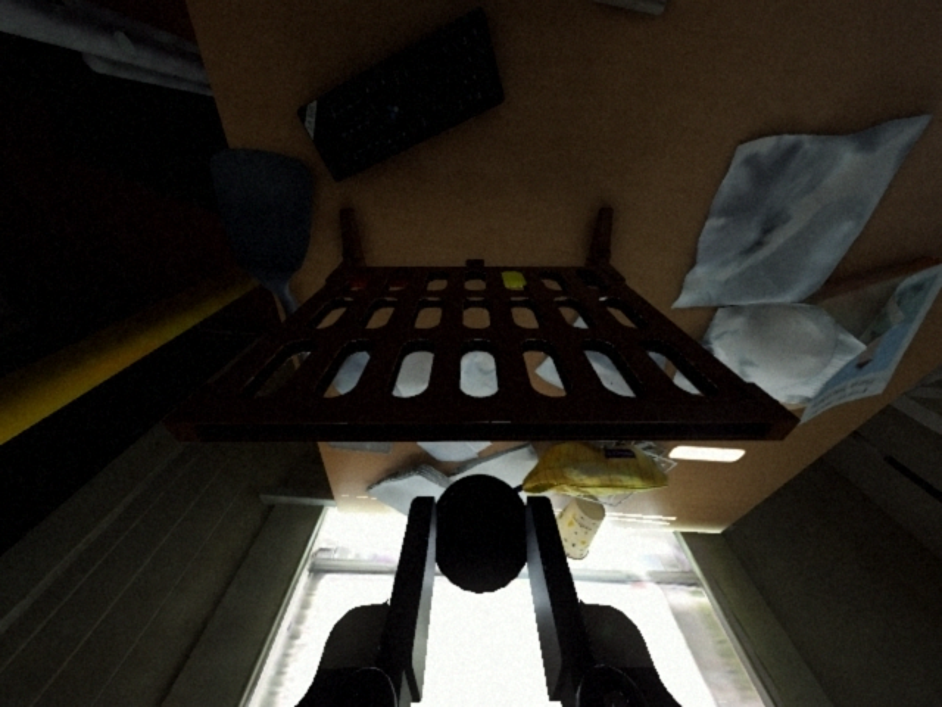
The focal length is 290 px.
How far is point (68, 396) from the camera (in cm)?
40.3
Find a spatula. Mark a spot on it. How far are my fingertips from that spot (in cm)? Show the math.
Where the fingertips would meet: pixel (480, 514), depth ≈ 9.4 cm
Spatula: pixel (270, 231), depth ≈ 28.5 cm
Ahead = object depth - fingertip depth = 28.5 - 9.4 = 19.1 cm
Right of the fingertips ≈ -20.1 cm
Down from the fingertips ≈ -17.2 cm
Distance = √(ahead² + right² + down²) = √(19.1² + (-20.1)² + (-17.2)²) = 32.6 cm
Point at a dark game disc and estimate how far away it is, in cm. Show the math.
Location: (467, 523)
Edges: (436, 533), (526, 533)
Apparent span = 526 - 436 = 90 px
Physical span ≈ 2.9 cm
Depth = focal length · physical span / apparent span = 290 · 2.9 / 90 = 9.3 cm
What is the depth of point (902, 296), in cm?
32.2
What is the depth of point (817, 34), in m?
0.225
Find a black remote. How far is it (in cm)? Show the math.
Location: (345, 136)
Edges: (318, 150), (494, 52)
Apparent span = √((494 - 318)² + (150 - 52)²) = 201 px
Physical span ≈ 15.8 cm
Depth = focal length · physical span / apparent span = 290 · 15.8 / 201 = 22.8 cm
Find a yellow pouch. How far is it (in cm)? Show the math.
Location: (599, 479)
Edges: (591, 494), (592, 445)
Apparent span = √((592 - 591)² + (494 - 445)²) = 49 px
Physical span ≈ 7.7 cm
Depth = focal length · physical span / apparent span = 290 · 7.7 / 49 = 45.6 cm
